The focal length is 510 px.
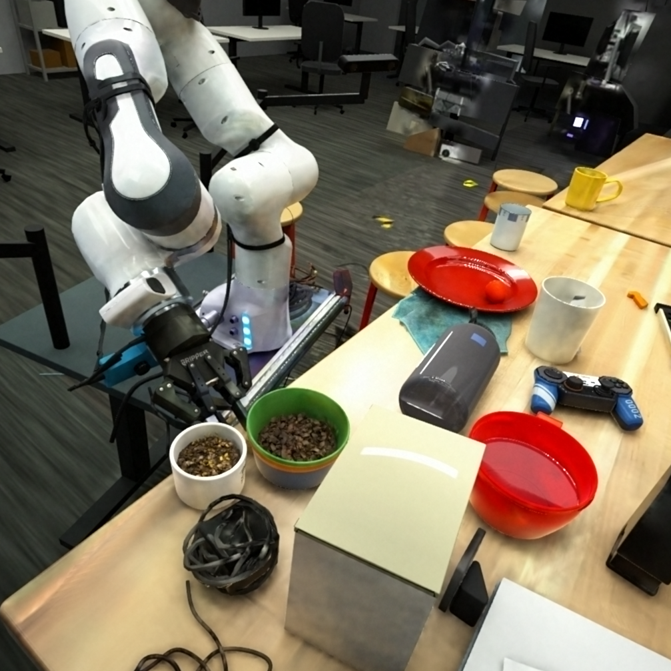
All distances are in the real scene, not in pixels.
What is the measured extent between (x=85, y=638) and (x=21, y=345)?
733mm

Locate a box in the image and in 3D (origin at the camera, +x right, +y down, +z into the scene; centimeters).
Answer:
(406, 542), at (5.2, 15.1, 37.1)

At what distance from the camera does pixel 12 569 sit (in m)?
1.445

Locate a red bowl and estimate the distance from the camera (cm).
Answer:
(522,456), 61.0 cm

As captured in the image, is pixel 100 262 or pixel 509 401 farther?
pixel 509 401

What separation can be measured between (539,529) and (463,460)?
162 mm

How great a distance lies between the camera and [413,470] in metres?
0.429

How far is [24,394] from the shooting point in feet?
6.511

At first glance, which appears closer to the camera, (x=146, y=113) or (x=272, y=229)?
(x=146, y=113)

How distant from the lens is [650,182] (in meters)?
1.837

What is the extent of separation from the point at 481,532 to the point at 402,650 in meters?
0.138

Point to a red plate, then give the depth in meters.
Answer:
(468, 266), 1.089 meters

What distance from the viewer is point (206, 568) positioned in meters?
0.433

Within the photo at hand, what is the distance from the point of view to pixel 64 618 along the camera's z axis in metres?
0.448

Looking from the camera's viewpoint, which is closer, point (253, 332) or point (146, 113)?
point (146, 113)

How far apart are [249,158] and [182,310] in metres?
0.355

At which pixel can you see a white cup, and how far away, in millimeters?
[555, 332], 807 millimeters

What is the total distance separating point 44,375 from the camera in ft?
6.818

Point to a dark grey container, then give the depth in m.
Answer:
(457, 353), 0.682 m

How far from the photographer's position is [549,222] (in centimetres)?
139.0

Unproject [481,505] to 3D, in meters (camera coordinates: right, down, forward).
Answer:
(0.160, 0.187, 0.559)

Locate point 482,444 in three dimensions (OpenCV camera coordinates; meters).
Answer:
(0.133, 0.099, 0.462)
